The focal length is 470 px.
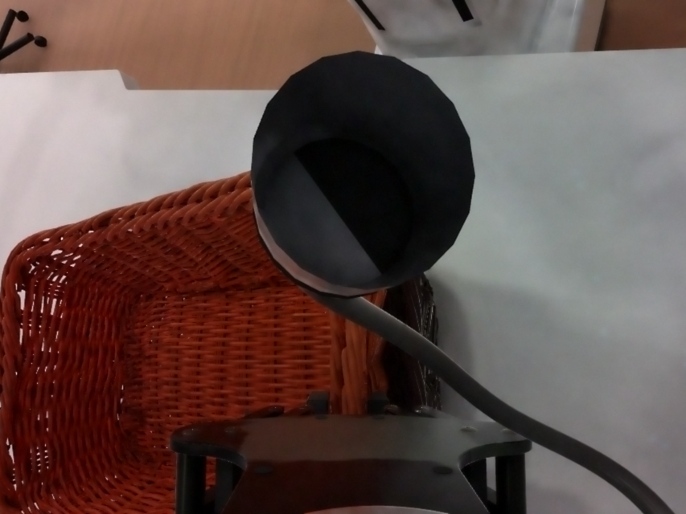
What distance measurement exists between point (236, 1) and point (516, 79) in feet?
5.42

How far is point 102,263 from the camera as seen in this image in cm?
34.4

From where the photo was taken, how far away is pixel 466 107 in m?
0.32

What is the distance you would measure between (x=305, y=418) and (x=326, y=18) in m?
1.50

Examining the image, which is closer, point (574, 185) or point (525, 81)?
point (574, 185)

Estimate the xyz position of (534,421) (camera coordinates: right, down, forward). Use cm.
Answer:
(3.1, 2.6, 7.5)

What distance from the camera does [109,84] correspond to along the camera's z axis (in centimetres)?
58.3

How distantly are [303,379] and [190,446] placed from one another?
0.17 meters

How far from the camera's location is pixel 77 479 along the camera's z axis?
0.34 metres

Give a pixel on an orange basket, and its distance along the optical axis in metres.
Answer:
(358, 366), 0.166 metres

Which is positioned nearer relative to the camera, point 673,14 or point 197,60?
point 673,14

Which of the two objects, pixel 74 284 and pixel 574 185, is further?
pixel 74 284

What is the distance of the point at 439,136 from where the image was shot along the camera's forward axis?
0.061ft

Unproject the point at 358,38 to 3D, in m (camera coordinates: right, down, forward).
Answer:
(0.044, -0.622, 1.348)

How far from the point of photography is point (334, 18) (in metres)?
1.41

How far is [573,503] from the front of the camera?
25.1 cm

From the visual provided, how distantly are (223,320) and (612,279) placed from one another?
0.24 metres

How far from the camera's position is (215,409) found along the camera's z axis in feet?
1.03
